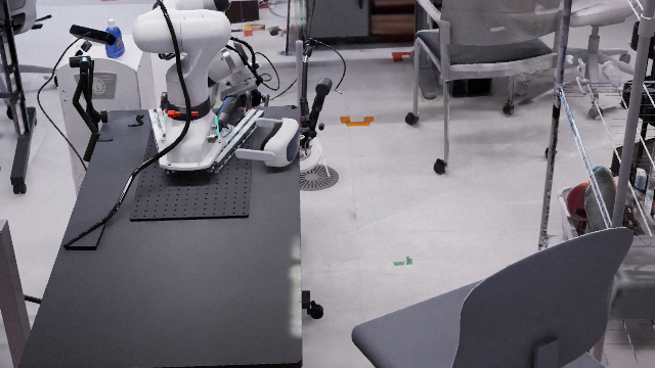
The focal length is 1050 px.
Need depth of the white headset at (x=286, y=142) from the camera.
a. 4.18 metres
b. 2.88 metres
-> b.
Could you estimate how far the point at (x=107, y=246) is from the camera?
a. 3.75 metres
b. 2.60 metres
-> b.
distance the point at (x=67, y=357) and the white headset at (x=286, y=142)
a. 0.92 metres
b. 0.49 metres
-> a.
